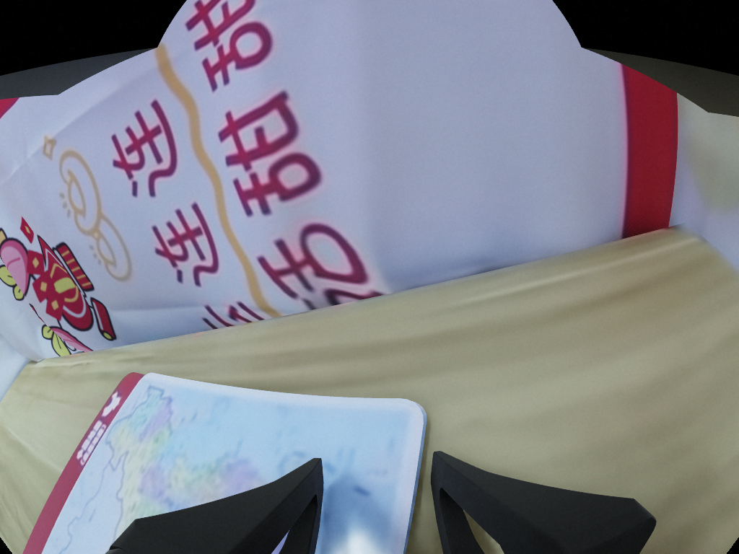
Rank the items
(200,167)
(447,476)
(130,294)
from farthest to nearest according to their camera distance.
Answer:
(130,294) > (200,167) > (447,476)

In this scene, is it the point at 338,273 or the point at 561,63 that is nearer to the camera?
the point at 561,63

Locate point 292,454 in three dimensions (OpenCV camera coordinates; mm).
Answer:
(-33, 76, 115)

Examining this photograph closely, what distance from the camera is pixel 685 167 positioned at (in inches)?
5.77

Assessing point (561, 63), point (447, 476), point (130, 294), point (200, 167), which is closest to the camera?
point (447, 476)

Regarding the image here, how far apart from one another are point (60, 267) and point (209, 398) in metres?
0.299

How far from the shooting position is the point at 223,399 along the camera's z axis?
0.154 metres

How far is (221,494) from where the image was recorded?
0.103m

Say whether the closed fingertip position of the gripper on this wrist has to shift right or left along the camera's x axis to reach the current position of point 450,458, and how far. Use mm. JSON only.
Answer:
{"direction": "right", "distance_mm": 22}

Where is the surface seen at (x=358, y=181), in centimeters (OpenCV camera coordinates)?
(-0.6, -5.4, 16.9)

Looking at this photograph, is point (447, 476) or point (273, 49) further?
point (273, 49)

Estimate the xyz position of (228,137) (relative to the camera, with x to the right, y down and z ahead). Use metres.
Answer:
(-0.085, -0.084, 0.162)

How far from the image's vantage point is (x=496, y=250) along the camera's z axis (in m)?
0.189

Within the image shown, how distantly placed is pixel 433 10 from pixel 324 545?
223mm

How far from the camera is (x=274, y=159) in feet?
0.525

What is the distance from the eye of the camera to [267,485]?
0.201 ft

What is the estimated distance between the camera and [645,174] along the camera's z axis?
0.530ft

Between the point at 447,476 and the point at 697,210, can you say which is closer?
the point at 447,476

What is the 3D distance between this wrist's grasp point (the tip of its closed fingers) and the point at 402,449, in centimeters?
1.4

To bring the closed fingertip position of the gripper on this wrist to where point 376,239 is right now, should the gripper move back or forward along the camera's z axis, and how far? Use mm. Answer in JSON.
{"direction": "forward", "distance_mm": 93}

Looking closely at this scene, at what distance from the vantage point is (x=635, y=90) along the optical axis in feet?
0.421

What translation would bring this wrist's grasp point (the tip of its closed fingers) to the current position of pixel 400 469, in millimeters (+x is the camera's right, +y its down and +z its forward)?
(9, 1, 2)

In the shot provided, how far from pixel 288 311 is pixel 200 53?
19.9 cm

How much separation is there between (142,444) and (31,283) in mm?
344

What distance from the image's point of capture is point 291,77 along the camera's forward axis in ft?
0.445

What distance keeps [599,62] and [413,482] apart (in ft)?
0.697

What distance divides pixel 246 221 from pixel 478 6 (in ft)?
0.583
